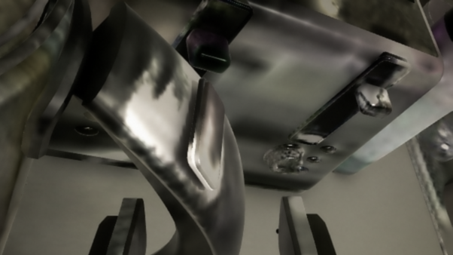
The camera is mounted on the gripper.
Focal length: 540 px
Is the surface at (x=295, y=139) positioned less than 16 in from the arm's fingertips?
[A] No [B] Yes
[B] Yes
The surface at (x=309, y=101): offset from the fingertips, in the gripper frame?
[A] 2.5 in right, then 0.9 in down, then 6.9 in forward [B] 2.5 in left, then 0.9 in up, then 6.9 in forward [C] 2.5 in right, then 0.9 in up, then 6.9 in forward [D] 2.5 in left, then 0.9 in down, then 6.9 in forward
[A] 2.5 in right, then 0.9 in down, then 6.9 in forward
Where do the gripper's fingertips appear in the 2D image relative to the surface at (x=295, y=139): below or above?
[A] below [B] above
[A] below
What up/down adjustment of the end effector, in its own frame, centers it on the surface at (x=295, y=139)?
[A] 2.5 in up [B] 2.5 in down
[B] 2.5 in down
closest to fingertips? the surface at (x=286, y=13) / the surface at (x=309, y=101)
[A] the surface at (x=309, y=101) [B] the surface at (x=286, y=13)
[B] the surface at (x=286, y=13)
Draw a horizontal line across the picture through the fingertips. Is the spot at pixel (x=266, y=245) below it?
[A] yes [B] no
[A] yes
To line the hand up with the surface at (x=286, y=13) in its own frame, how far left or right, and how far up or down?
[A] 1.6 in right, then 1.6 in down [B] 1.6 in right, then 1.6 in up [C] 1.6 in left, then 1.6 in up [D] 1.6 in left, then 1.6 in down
[B] 1.6 in right, then 1.6 in up
